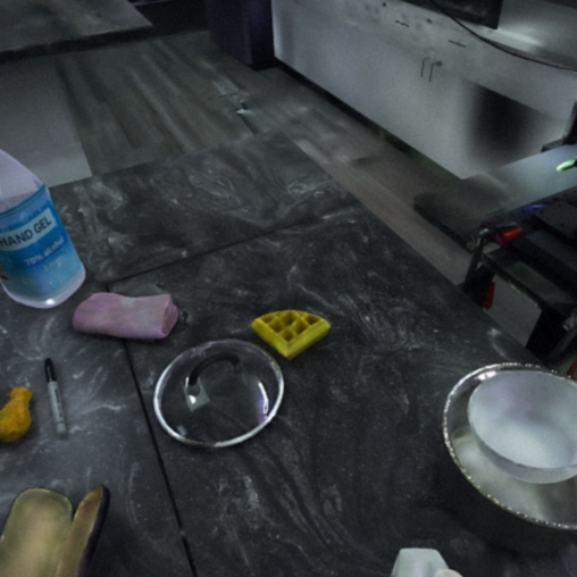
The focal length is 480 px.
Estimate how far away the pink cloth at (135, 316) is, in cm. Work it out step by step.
Real size: about 15.0 cm
Edges: (73, 315), (176, 317)
Size in pixels = sqrt((176 - 73)^2 + (317 - 315)^2) = 103 px
Distance from the camera = focal length * real size / size in pixels = 480 * 15.0 / 103 = 69.9 cm
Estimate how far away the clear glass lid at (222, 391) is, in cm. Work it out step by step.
Real size: about 16.9 cm
Edges: (155, 414), (281, 372)
Size in pixels = sqrt((281 - 155)^2 + (414 - 372)^2) = 133 px
Distance from the camera = focal length * real size / size in pixels = 480 * 16.9 / 133 = 61.0 cm
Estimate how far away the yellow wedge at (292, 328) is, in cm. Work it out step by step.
Real size: about 6.6 cm
Edges: (280, 311), (306, 348)
Size in pixels = sqrt((306 - 280)^2 + (348 - 311)^2) = 45 px
Distance from the camera = focal length * real size / size in pixels = 480 * 6.6 / 45 = 70.4 cm
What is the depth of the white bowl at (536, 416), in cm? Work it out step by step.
Real size: about 11.6 cm
Edges: (512, 370), (554, 482)
Size in pixels = sqrt((554 - 512)^2 + (482 - 370)^2) = 120 px
Distance from the camera = focal length * real size / size in pixels = 480 * 11.6 / 120 = 46.4 cm
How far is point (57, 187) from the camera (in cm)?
103.3
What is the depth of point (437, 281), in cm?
76.6
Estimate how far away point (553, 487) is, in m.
0.52
